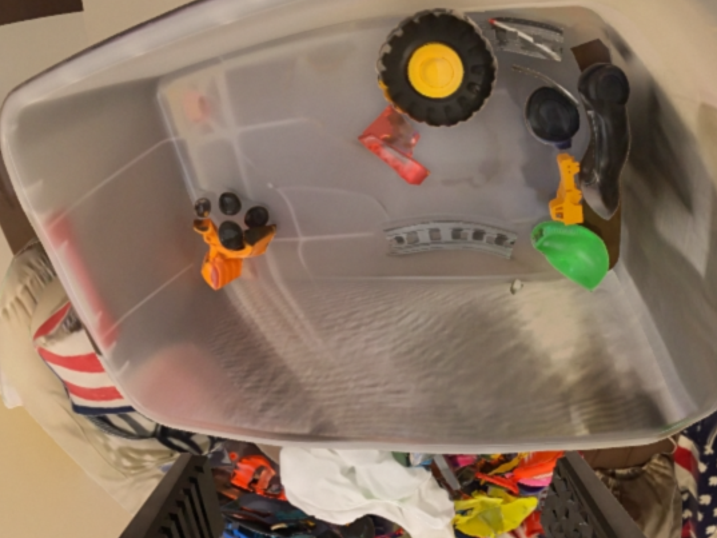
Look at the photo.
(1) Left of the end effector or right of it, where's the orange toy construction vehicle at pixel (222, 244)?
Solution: Left!
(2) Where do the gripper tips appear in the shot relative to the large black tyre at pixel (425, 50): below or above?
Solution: In the shot, the gripper tips are below the large black tyre at pixel (425, 50).
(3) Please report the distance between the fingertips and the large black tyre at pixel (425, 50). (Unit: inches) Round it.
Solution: 10 inches, roughly.
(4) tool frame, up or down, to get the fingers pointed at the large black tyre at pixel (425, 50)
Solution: It's up in the gripper's frame.
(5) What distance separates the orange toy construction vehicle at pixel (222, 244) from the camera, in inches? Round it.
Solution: I'd say 14 inches.
